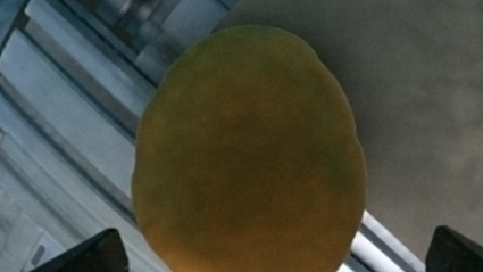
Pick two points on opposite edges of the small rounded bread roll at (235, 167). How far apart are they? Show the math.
Physical span ~ 6.2 cm
Edges: (134, 167), (365, 167)
Span in pixels = 365 - 134 = 231 px
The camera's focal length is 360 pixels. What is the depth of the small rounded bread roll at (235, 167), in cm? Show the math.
Distance = focal length * physical span / span in pixels = 360 * 6.2 / 231 = 9.7 cm
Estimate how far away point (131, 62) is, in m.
0.15
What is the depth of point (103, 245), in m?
0.08
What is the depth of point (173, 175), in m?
0.09
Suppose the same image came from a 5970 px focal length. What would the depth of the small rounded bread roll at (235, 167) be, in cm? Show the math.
Distance = focal length * physical span / span in pixels = 5970 * 6.2 / 231 = 160.2 cm
